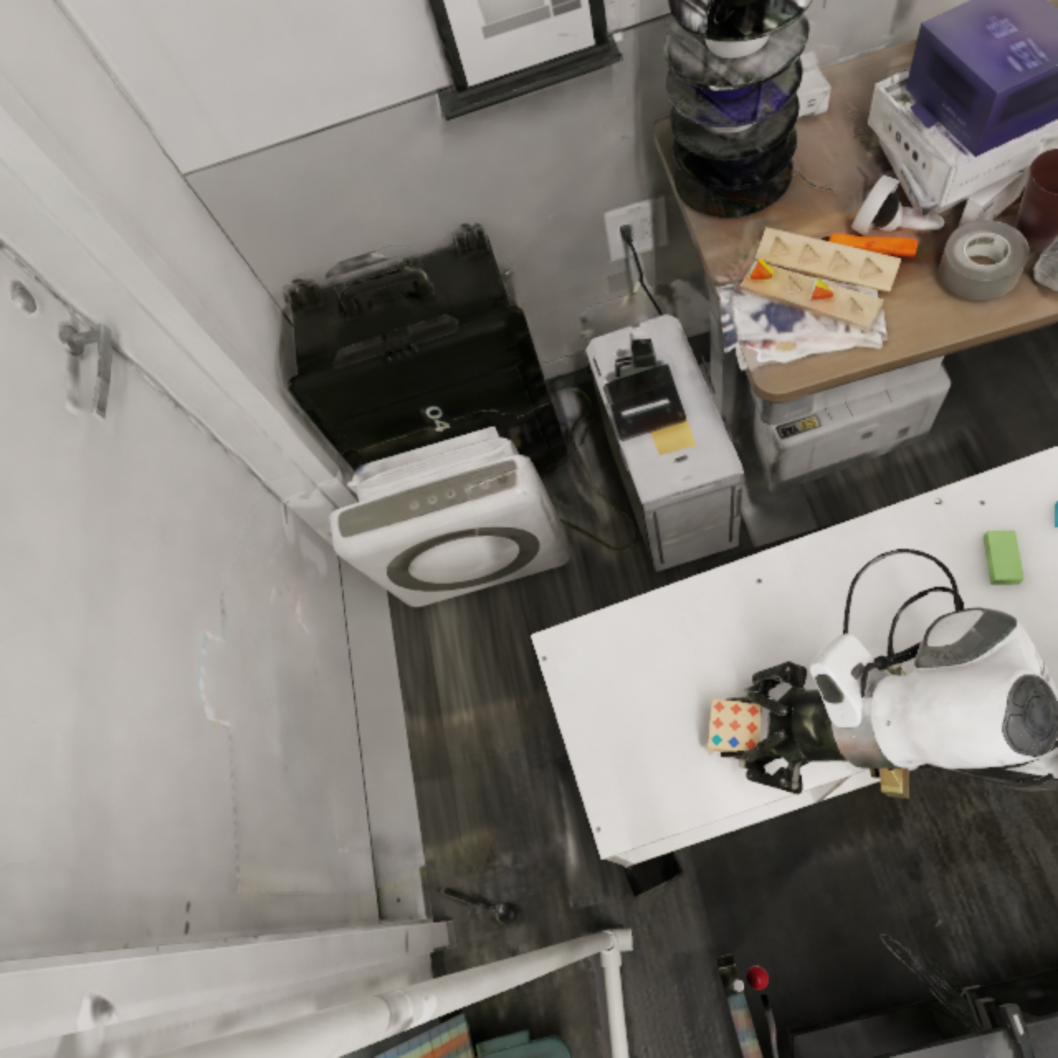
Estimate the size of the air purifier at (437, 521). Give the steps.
Real size ≈ 43.7 cm
Edges: (335, 551), (545, 490)
Size in the image = √((545 - 335)² + (551 - 490)²) = 219 px
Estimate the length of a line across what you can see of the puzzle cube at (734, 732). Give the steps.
Real size ≈ 5.8 cm
Edges: (733, 752), (736, 701)
Size in the image = √((736 - 733)² + (752 - 701)²) = 51 px
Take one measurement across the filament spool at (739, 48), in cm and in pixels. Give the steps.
Real size ≈ 19.7 cm
Edges: (666, 55), (806, 43)
Size in the image = √((806 - 666)² + (55 - 43)²) = 141 px
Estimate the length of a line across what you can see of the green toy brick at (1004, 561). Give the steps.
Real size ≈ 6.8 cm
Edges: (999, 530), (1008, 585)
Size in the image = √((1008 - 999)² + (585 - 530)²) = 56 px
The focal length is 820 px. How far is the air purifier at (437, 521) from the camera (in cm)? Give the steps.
Distance = focal length · real size / size in the image = 820 · 43.7 / 219 = 163.6 cm
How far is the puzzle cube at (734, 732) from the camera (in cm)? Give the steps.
Distance = focal length · real size / size in the image = 820 · 5.8 / 51 = 93.3 cm
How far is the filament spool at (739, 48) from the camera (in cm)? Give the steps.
Distance = focal length · real size / size in the image = 820 · 19.7 / 141 = 114.6 cm
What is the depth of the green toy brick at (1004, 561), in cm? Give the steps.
Distance = focal length · real size / size in the image = 820 · 6.8 / 56 = 99.6 cm
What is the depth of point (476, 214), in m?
1.660
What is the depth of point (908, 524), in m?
1.063
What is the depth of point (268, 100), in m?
1.358
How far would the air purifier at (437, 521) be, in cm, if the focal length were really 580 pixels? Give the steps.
Distance = focal length · real size / size in the image = 580 · 43.7 / 219 = 115.7 cm
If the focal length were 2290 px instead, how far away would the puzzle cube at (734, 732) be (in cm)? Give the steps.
Distance = focal length · real size / size in the image = 2290 · 5.8 / 51 = 260.4 cm
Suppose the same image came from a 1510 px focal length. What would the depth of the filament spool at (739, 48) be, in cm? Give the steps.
Distance = focal length · real size / size in the image = 1510 · 19.7 / 141 = 211.0 cm
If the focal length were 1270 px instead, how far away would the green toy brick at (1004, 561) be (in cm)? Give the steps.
Distance = focal length · real size / size in the image = 1270 · 6.8 / 56 = 154.2 cm
